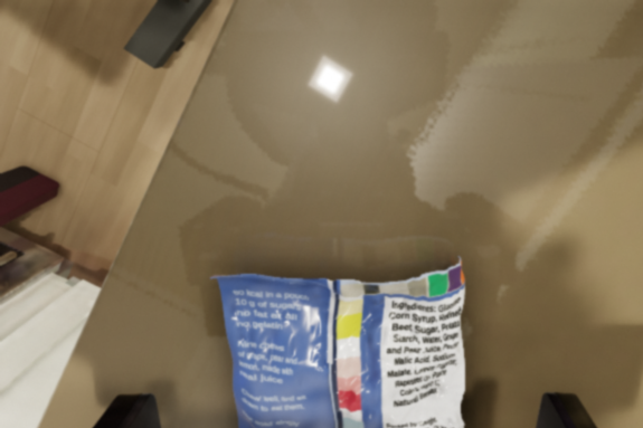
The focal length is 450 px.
Prompt: If I want the fingers aimed exactly at the spot at column 612, row 312, how do I shift them without going forward (inches)?
Response: 2.8 in to the right / 0.5 in up

Prompt: In the left-right direction, how far is the spot at column 455, row 378 from the fingers (inches)?
Response: 1.1 in to the right

Prompt: Where does the spot at column 639, row 28 lie vertically with respect to the gripper's line of approach, according to the wrist camera (inches)?
Response: 3.3 in up

Prompt: How far forward of the tool tip is the spot at column 639, row 28, along the tool axis (inches)?
Response: 0.6 in

Prompt: In this wrist-cam shot, is the spot at column 639, row 28 on the left or the right side of the fingers?
Response: right

Prompt: What is the depth gap between the gripper fingertips and the spot at column 455, row 378, along the approach direction only (inches)?
Response: 0.3 in

Prompt: How far forward of the tool tip is the spot at column 612, row 312, along the tool axis (inches)?
Response: 0.5 in

